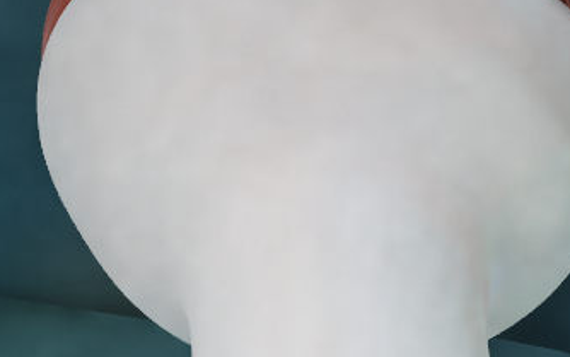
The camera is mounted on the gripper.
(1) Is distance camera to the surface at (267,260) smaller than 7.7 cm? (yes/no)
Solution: no
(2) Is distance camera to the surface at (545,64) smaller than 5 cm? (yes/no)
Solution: no
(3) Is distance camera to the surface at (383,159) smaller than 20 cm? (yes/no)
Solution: yes
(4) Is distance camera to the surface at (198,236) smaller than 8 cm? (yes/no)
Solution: no
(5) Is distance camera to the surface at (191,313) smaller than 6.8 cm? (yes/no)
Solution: no
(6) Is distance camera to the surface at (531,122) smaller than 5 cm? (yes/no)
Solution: no
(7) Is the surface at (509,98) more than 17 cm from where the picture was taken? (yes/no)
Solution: no
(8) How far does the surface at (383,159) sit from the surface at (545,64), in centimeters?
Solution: 1.4
